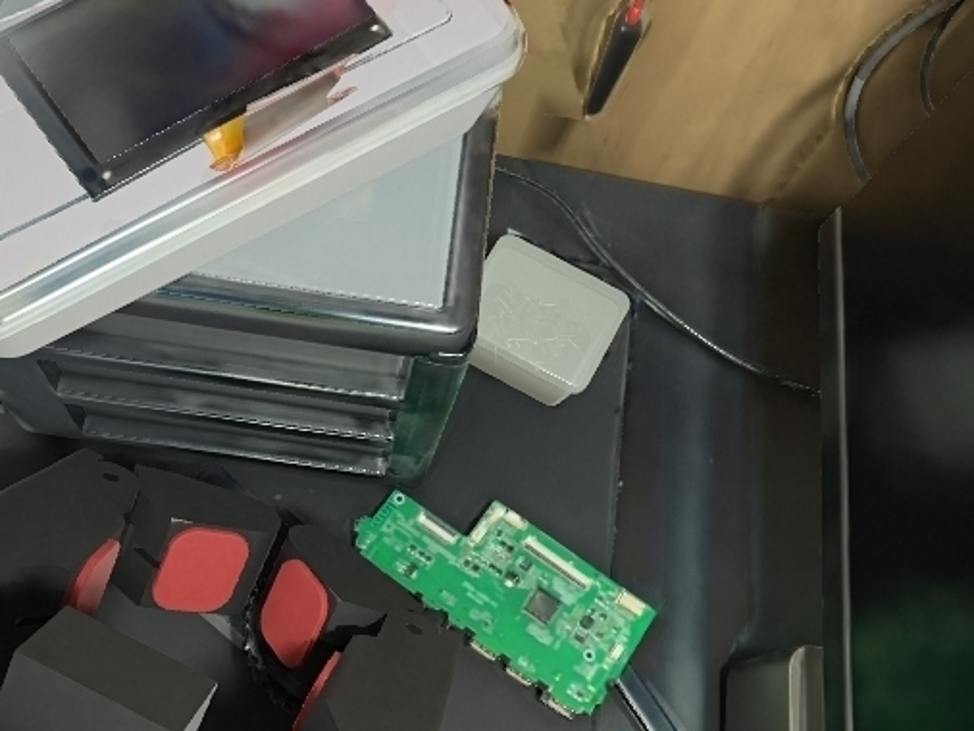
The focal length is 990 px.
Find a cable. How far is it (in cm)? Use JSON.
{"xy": [913, 24], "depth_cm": 39.2}
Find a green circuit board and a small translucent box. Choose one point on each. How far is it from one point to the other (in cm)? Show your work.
Green circuit board: pixel (486, 591), depth ≈ 42.3 cm
Small translucent box: pixel (547, 358), depth ≈ 42.9 cm
Gap in the image plane ≈ 10.4 cm
Depth gap = 42.9 - 42.3 = 0.6 cm
Total distance = sqrt(gap in the image plane^2 + depth gap^2) = sqrt(10.4^2 + 0.6^2) = 10.4 cm
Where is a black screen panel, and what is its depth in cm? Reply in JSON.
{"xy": [274, 43], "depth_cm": 27.8}
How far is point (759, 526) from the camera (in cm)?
46.3
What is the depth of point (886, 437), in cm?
33.3
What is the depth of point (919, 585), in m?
0.299
